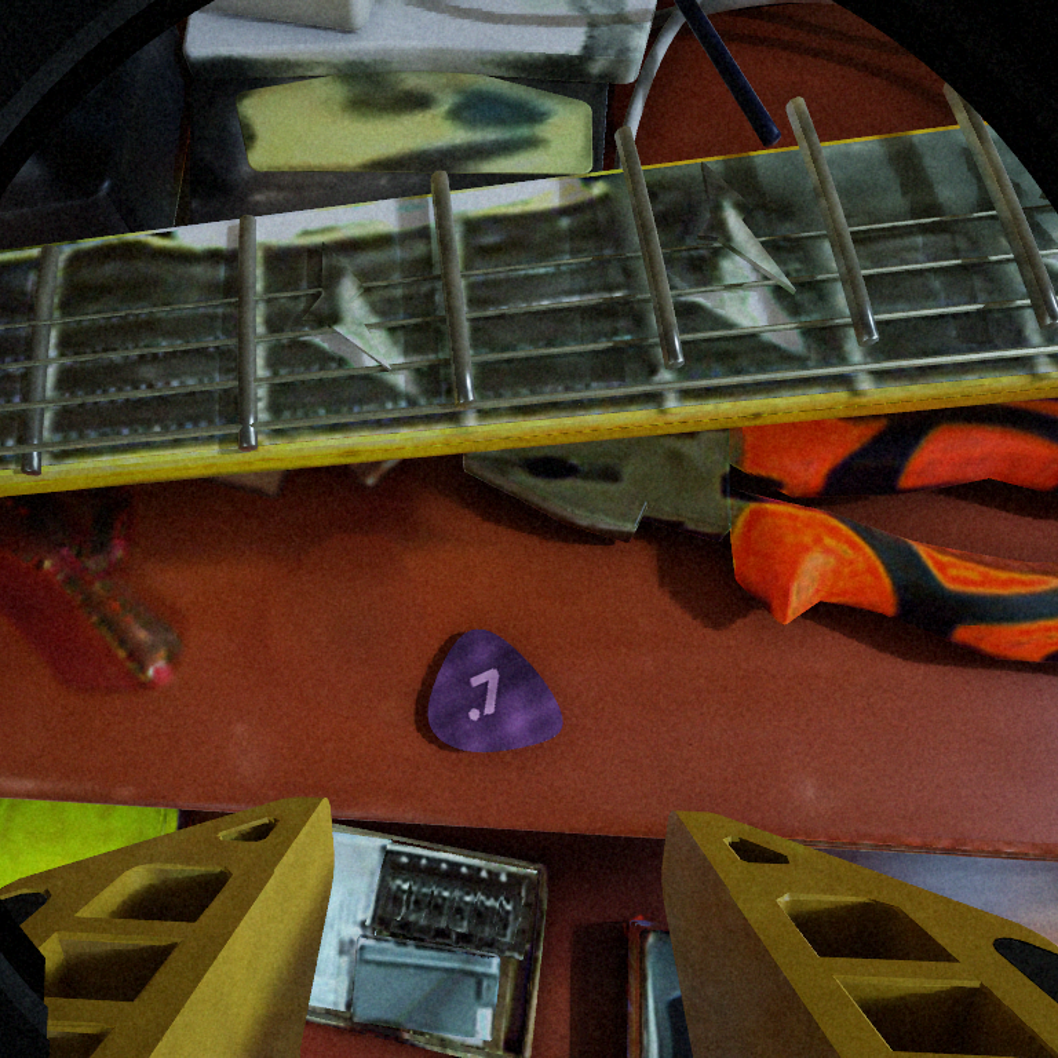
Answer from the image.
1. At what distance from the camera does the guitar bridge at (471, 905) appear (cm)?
About 36.7 cm.
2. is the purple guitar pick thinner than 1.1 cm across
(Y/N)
N.
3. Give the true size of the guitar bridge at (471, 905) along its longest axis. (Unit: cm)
About 7.7 cm.
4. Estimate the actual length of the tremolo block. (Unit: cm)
About 6.8 cm.
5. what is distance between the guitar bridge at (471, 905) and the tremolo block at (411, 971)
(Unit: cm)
About 4.0 cm.
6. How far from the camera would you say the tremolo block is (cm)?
About 35.8 cm.
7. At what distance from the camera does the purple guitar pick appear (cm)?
About 15.2 cm.
